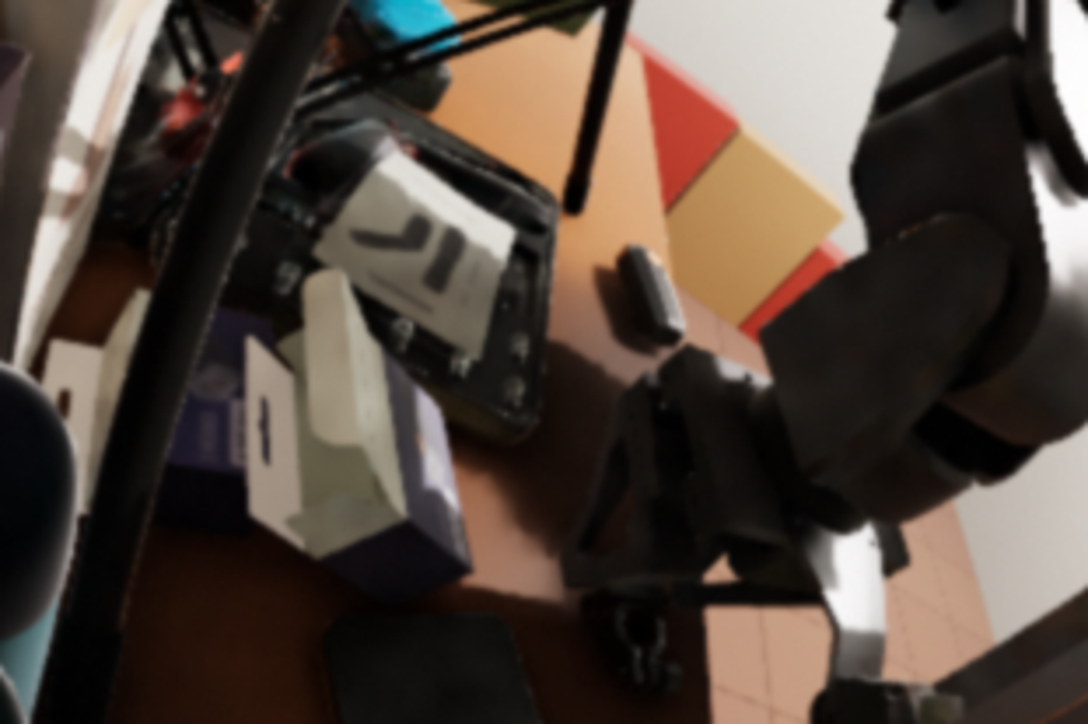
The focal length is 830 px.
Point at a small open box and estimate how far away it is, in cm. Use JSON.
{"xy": [337, 438], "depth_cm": 21.2}
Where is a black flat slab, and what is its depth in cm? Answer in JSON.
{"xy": [407, 694], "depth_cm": 26.0}
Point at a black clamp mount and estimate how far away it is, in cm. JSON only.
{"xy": [620, 599], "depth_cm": 33.5}
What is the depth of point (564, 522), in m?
0.372
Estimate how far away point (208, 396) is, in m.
0.251
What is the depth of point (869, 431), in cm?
20.5
